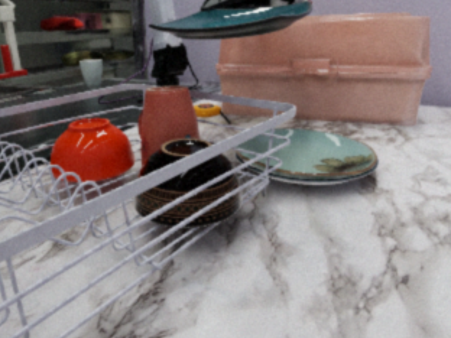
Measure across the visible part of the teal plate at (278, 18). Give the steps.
Real size ≈ 17.4 cm
Edges: (156, 29), (304, 17)
Size in the image = sqrt((304 - 156)^2 + (29 - 17)^2) = 148 px
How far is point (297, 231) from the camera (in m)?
0.348
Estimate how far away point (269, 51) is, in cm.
72.3
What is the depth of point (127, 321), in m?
0.249
